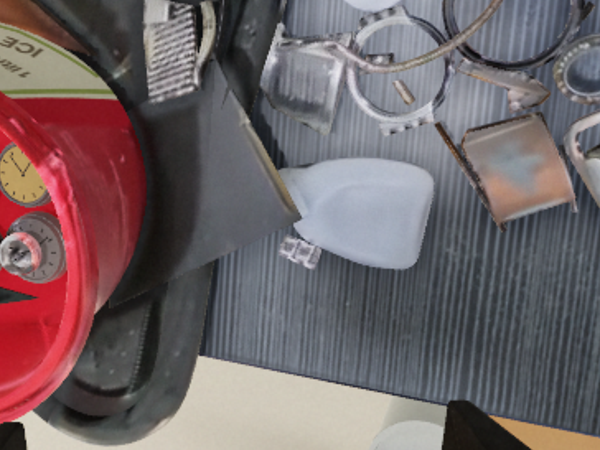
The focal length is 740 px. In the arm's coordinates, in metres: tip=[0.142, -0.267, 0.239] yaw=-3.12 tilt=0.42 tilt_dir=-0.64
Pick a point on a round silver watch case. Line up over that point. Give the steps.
Round silver watch case: pixel (592, 55)
Spot straight below the gripper: (391, 218)
Gap right in the picture ≈ 0.060 m
Gap up in the picture ≈ 0.058 m
Picture right, in the arm's axes = (cos(yaw), sin(yaw)) = (cos(-3.12), sin(-3.12)) = (-1.000, -0.022)
Picture up, in the arm's axes = (-sin(yaw), cos(yaw)) = (0.022, -1.000)
Move = gap right * picture right + gap up * picture up = 0.060 * (-1.000, -0.022) + 0.058 * (0.022, -1.000) = (-0.059, -0.059) m
Goal = tip + move = (0.142, -0.267) + (-0.059, -0.059) = (0.083, -0.326) m
Distance to move = sqrt((-0.059)^2 + (-0.059)^2) = 0.083 m
Lined up before moving (within 0.02 m)? 0.083 >= 0.02, so no
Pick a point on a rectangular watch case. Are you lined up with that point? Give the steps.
Rectangular watch case: pixel (533, 182)
Spot straight below the gripper: (391, 218)
Gap right in the picture ≈ 0.045 m
Gap up in the picture ≈ 0.017 m
Picture right, in the arm's axes = (cos(yaw), sin(yaw)) = (cos(-3.12), sin(-3.12)) = (-1.000, -0.022)
Picture up, in the arm's axes = (-sin(yaw), cos(yaw)) = (0.022, -1.000)
Move = gap right * picture right + gap up * picture up = 0.045 * (-1.000, -0.022) + 0.017 * (0.022, -1.000) = (-0.045, -0.018) m
Goal = tip + move = (0.142, -0.267) + (-0.045, -0.018) = (0.097, -0.285) m
Distance to move = sqrt((-0.045)^2 + (-0.018)^2) = 0.048 m
Lined up (within 0.02 m)? 0.048 >= 0.02, so no
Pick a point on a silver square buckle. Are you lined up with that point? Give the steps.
Silver square buckle: pixel (587, 170)
Spot straight below the gripper: (391, 218)
Gap right in the picture ≈ 0.061 m
Gap up in the picture ≈ 0.022 m
Picture right, in the arm's axes = (cos(yaw), sin(yaw)) = (cos(-3.12), sin(-3.12)) = (-1.000, -0.022)
Picture up, in the arm's axes = (-sin(yaw), cos(yaw)) = (0.022, -1.000)
Move = gap right * picture right + gap up * picture up = 0.061 * (-1.000, -0.022) + 0.022 * (0.022, -1.000) = (-0.061, -0.023) m
Goal = tip + move = (0.142, -0.267) + (-0.061, -0.023) = (0.081, -0.290) m
Distance to move = sqrt((-0.061)^2 + (-0.023)^2) = 0.065 m
Lined up (within 0.02 m)? 0.065 >= 0.02, so no
